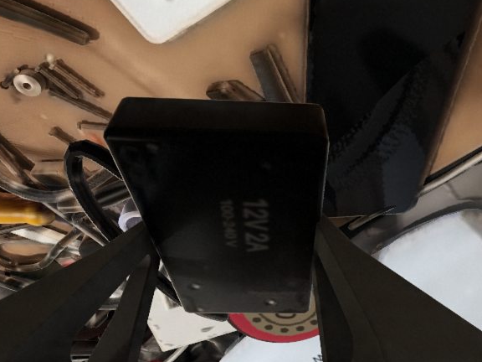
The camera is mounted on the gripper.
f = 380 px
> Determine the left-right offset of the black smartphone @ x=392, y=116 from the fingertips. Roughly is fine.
8 cm right
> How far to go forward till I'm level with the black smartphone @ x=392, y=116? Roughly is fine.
~8 cm
